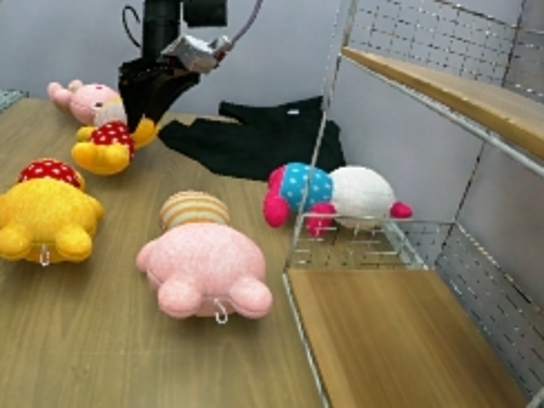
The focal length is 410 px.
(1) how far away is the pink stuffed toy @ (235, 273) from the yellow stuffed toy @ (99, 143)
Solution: 316 millimetres.
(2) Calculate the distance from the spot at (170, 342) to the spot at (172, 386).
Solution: 49 millimetres.
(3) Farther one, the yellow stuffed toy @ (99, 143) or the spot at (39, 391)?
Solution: The yellow stuffed toy @ (99, 143).
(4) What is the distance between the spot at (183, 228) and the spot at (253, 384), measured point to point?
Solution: 149 millimetres.
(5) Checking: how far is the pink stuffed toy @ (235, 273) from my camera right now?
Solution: 342 millimetres.
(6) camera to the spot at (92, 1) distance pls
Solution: 796 millimetres.
